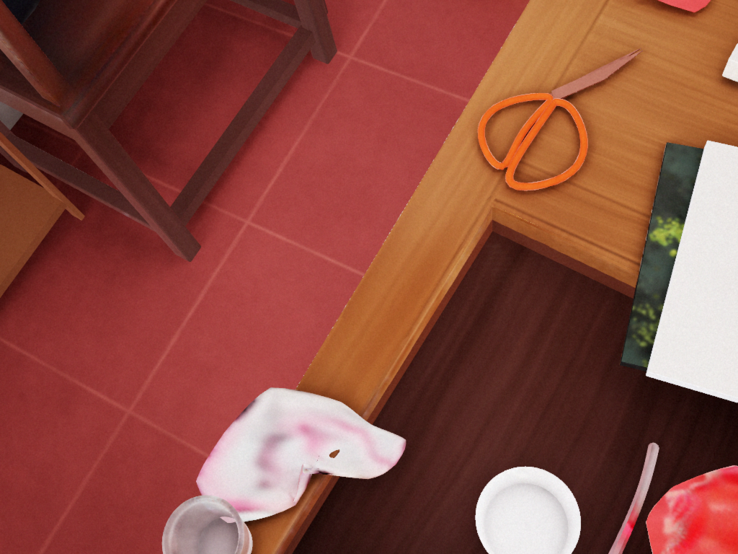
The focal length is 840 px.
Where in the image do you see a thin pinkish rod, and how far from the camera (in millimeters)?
(630,521), 636 millimeters

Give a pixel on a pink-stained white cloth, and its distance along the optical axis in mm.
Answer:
[262,468], 640 mm

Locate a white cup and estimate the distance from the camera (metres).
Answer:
(513, 517), 0.652 metres

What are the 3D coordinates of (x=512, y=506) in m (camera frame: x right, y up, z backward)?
(0.112, -0.180, -0.655)

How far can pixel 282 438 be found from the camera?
0.646 metres

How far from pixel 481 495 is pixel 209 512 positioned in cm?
20.1

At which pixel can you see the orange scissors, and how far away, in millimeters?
(588, 78), 736 millimeters

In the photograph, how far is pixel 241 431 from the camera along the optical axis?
25.44 inches

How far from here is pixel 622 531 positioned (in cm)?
63.5

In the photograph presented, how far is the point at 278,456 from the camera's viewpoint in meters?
0.643

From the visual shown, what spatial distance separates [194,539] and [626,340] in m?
0.359

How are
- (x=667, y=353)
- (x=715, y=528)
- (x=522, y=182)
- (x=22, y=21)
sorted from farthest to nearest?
1. (x=22, y=21)
2. (x=522, y=182)
3. (x=667, y=353)
4. (x=715, y=528)

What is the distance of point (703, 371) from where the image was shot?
61.3 centimetres

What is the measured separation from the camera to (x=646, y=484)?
0.645 m

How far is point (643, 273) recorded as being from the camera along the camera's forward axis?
65.9 centimetres

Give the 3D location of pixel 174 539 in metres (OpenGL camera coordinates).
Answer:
(-0.139, -0.186, -0.594)

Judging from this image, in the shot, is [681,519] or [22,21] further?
[22,21]

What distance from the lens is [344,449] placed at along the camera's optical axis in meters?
0.653

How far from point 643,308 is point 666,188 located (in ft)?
0.351

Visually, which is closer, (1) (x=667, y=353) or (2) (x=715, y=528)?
(2) (x=715, y=528)

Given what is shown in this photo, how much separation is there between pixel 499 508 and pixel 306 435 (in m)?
0.162
